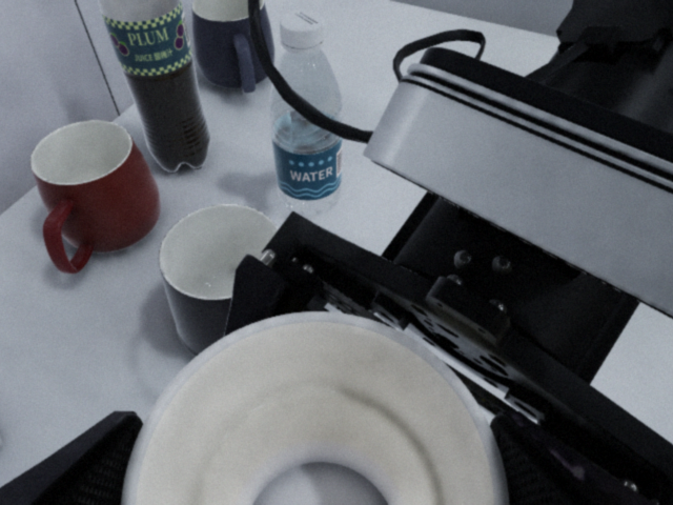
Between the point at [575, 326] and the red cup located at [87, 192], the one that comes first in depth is the point at [575, 326].
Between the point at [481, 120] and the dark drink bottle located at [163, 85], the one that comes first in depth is the point at [481, 120].
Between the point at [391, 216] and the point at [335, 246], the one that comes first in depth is the point at [335, 246].
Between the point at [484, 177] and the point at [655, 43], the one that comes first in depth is the point at [484, 177].
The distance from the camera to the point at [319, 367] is 13.2 centimetres.
